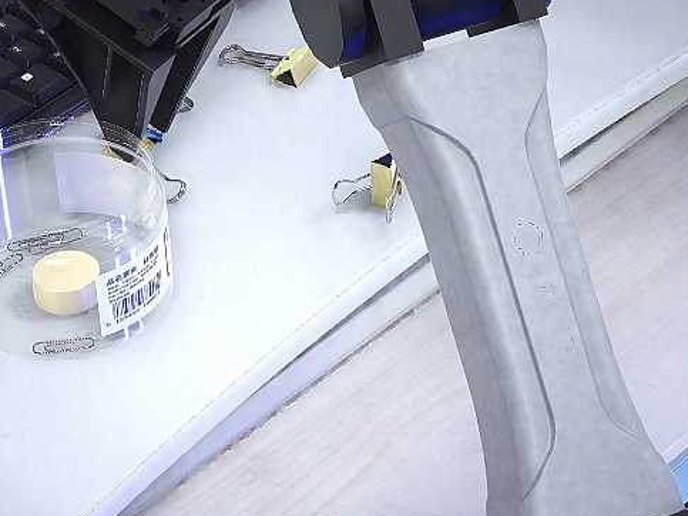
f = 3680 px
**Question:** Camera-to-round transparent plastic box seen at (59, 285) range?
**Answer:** About 1.65 meters.

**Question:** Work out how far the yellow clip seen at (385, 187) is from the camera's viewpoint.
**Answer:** About 1.75 meters.

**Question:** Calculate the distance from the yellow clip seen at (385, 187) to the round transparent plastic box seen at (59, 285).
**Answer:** About 0.18 meters.

